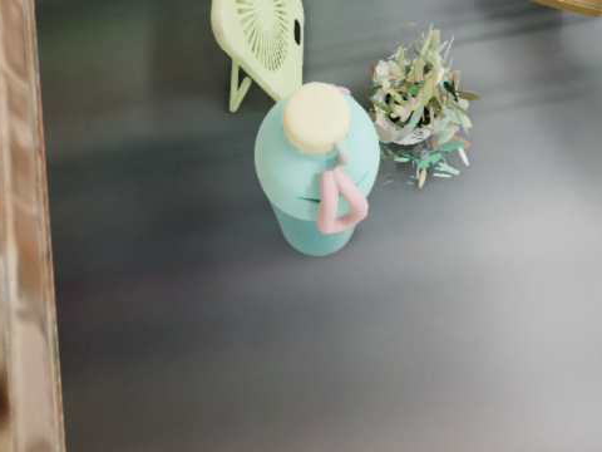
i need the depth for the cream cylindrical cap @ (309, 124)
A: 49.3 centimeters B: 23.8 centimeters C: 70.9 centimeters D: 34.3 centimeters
B: 23.8 centimeters
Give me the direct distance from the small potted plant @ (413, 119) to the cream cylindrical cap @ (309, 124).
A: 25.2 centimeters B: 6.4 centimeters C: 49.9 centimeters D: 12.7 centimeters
A: 25.2 centimeters
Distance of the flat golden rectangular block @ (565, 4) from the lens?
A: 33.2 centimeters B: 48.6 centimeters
B: 48.6 centimeters
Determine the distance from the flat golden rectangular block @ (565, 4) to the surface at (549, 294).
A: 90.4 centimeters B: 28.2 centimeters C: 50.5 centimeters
B: 28.2 centimeters
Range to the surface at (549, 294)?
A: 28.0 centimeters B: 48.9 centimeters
B: 48.9 centimeters
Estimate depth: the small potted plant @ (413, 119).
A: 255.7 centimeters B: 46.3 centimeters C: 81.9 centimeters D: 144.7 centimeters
B: 46.3 centimeters
